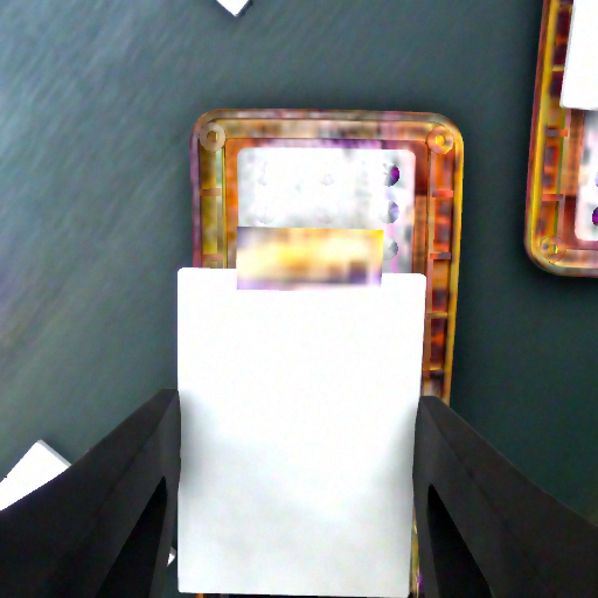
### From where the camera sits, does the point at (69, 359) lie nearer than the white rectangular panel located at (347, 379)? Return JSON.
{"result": false}

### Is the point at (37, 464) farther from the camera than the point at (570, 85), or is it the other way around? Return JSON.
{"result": "point at (37, 464)"}

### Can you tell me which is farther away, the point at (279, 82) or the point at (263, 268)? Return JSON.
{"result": "point at (279, 82)"}

